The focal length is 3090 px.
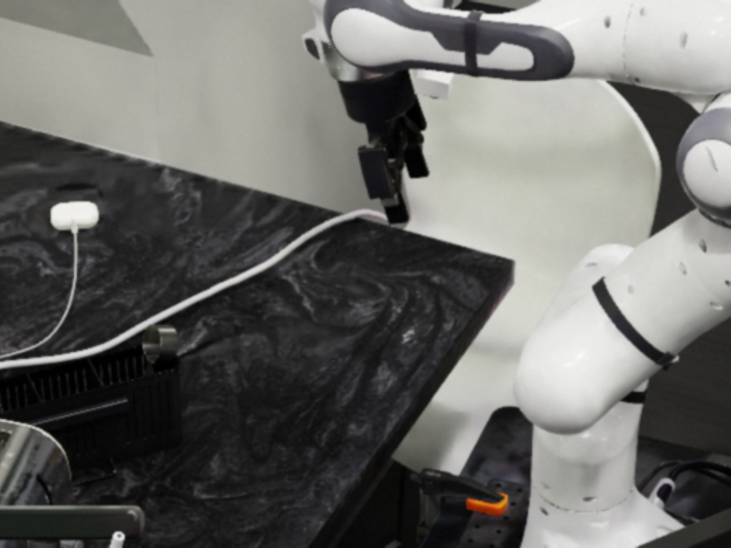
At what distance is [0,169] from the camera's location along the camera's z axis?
12.970ft

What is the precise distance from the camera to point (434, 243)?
382.6 centimetres

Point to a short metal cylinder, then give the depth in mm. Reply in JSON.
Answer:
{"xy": [161, 339], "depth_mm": 3444}

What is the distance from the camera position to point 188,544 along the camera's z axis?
11.105 feet

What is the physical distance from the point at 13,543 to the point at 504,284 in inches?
33.75

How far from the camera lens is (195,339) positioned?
3.674 m

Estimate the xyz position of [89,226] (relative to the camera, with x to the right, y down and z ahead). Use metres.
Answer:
(-0.343, -0.059, 3.843)

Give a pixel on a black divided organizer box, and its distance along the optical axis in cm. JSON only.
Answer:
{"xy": [110, 425], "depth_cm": 345.8}

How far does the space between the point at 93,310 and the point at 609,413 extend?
761mm

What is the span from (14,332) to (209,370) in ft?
0.809

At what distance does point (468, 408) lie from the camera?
4.015 m

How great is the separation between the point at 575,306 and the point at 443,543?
496mm

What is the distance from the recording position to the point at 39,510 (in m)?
2.702

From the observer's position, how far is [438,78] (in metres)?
3.146

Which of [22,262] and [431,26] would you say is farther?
[22,262]

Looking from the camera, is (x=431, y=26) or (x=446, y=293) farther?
(x=446, y=293)

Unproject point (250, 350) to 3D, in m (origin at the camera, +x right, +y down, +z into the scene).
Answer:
(-0.136, 0.090, 3.657)

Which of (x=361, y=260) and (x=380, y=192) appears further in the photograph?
(x=361, y=260)

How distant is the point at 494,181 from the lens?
427.5 cm

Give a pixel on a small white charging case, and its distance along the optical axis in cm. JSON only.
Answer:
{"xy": [88, 215], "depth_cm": 383.5}
